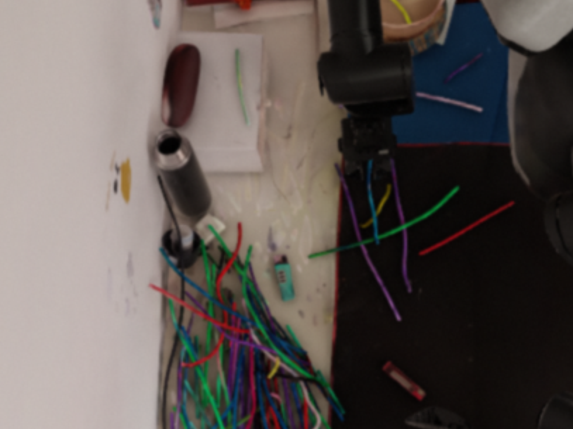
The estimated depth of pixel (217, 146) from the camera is 5.9ft.
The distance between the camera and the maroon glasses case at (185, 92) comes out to 5.9ft.
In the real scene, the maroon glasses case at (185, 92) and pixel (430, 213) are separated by 1.5ft, point to point.
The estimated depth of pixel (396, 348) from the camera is 5.6ft.
